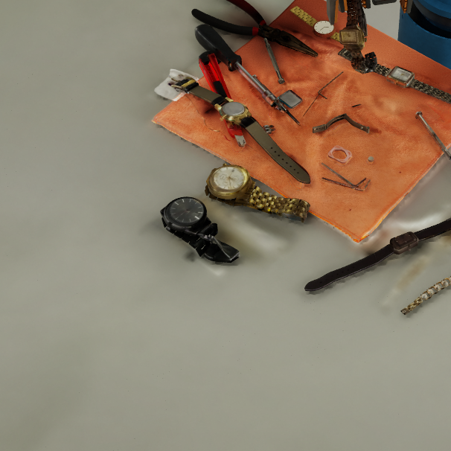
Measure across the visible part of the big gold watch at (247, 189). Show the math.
Real size ~ 11.6 cm
Endpoints: (208, 176), (308, 211)
Size in the image = sqrt((308 - 208)**2 + (211 - 176)**2) = 106 px
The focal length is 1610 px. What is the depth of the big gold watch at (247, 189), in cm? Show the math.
Depth = focal length * real size / size in the image = 1610 * 11.6 / 106 = 176.2 cm
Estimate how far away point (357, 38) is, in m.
1.642
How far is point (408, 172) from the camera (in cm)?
175.9
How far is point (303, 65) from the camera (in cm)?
187.7
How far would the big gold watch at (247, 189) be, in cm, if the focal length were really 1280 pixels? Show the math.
Depth = focal length * real size / size in the image = 1280 * 11.6 / 106 = 140.1 cm
